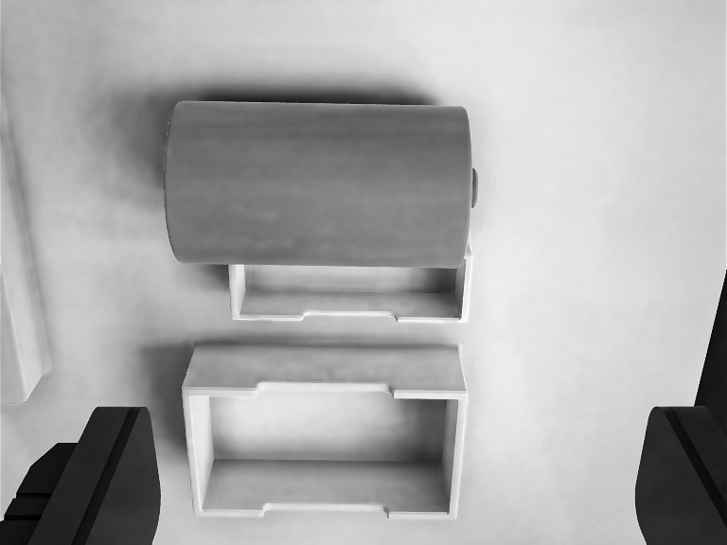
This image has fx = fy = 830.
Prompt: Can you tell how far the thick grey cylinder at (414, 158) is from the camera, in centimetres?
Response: roughly 15.5 cm

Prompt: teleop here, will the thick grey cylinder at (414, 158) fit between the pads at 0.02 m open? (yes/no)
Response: no

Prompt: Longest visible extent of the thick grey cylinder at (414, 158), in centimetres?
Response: roughly 5.8 cm

